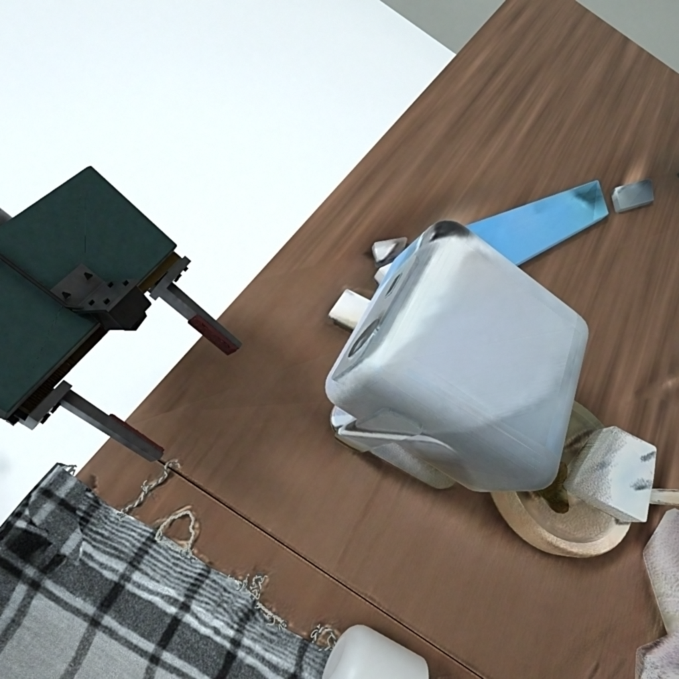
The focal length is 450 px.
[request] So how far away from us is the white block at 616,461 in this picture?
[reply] The camera is 486 millimetres from the white block at 616,461.
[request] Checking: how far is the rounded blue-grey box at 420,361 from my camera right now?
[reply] Roughly 318 millimetres from the viewpoint.
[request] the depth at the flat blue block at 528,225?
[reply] 649 millimetres.
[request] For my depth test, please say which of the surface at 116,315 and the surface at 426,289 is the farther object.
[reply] The surface at 426,289 is deeper.
